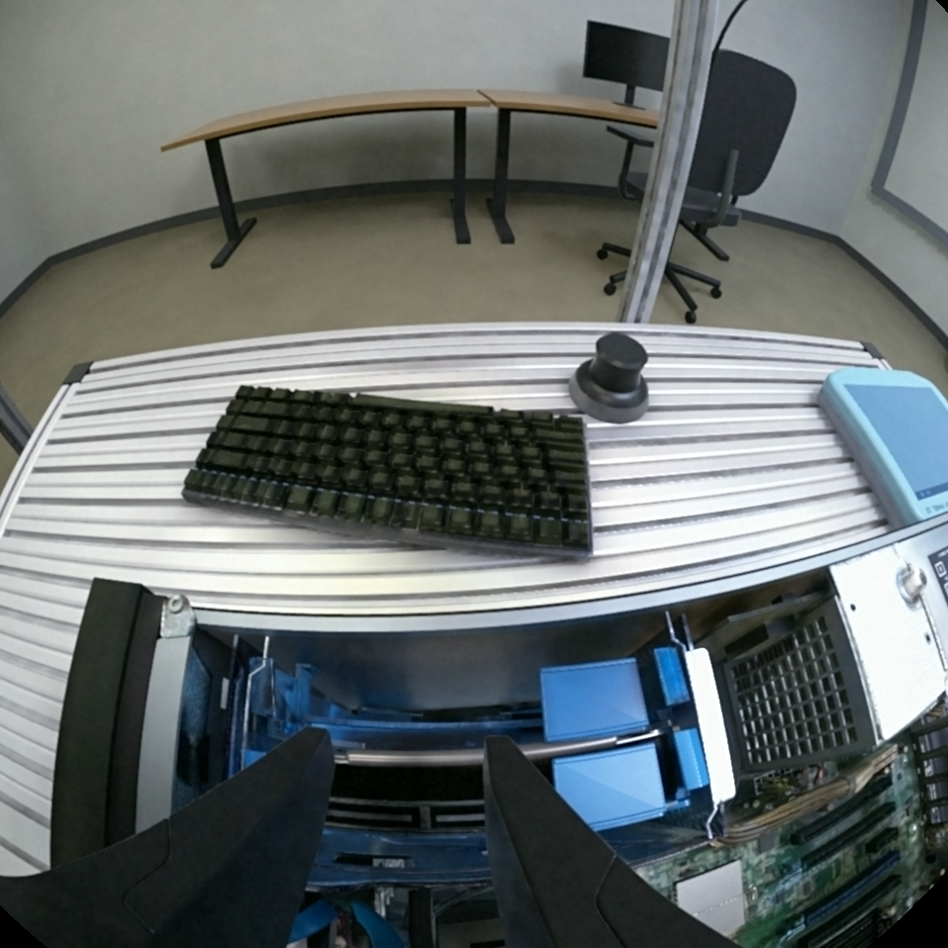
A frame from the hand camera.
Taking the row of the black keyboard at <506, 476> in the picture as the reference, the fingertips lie below it.
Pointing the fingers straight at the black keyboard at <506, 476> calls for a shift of 4.3cm to the right and 1.4cm up.
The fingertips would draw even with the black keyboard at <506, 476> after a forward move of 24.5cm.
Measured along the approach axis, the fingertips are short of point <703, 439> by 31.4cm.
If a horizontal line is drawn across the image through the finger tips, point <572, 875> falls below it.
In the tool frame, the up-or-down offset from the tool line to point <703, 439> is 3.4cm up.
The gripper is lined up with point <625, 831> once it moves 6.2cm to the right and 7.0cm down.
